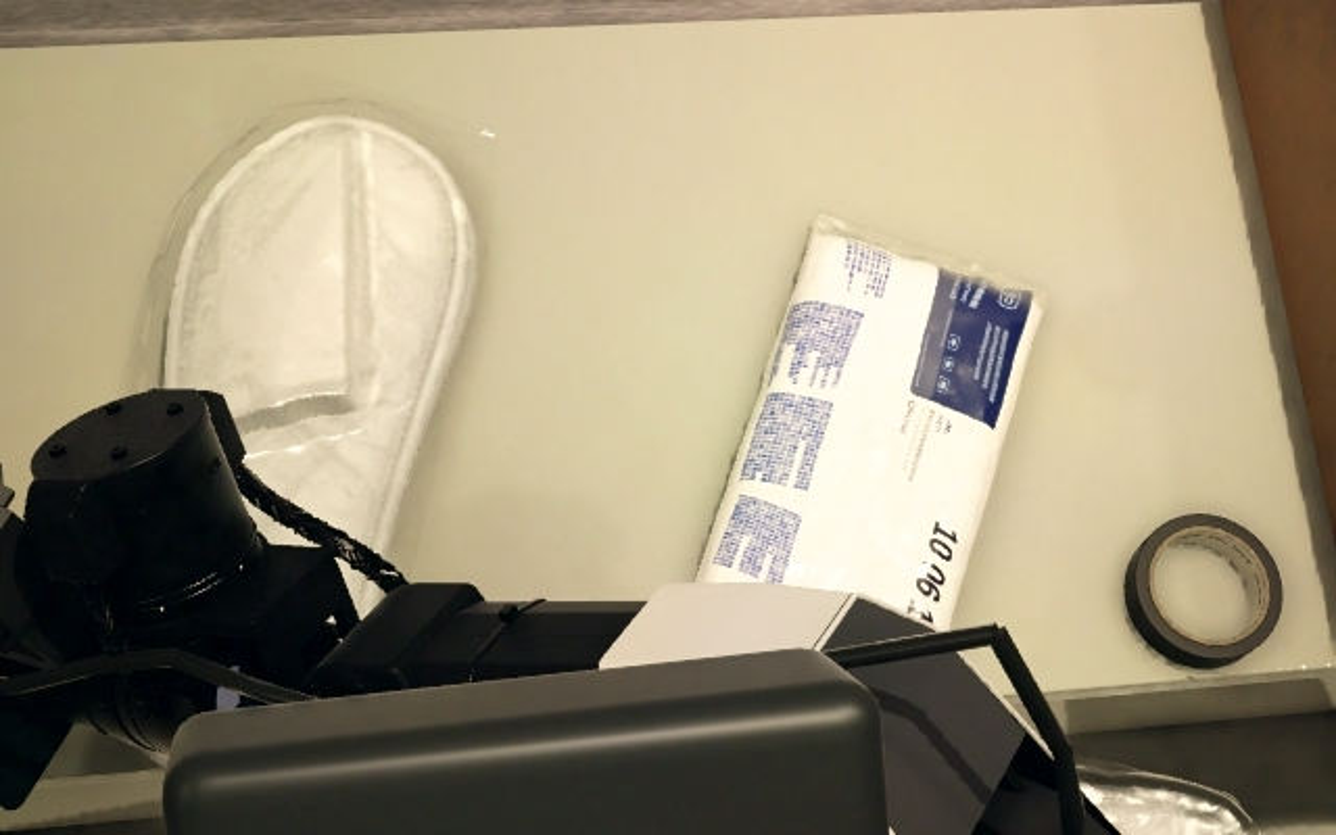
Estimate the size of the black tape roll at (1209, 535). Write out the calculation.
Actual span ≈ 6.2 cm
Edges: (1148, 536), (1258, 646)
Span in the image = √((1258 - 1148)² + (646 - 536)²) = 156 px
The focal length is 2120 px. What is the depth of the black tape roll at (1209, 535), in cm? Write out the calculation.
Depth = focal length · actual span / span in the image = 2120 · 6.2 / 156 = 84.3 cm
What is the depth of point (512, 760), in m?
0.310
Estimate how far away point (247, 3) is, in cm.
93.8
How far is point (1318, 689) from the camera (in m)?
1.032
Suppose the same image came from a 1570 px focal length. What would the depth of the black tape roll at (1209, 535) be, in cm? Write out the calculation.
Depth = focal length · actual span / span in the image = 1570 · 6.2 / 156 = 62.4 cm
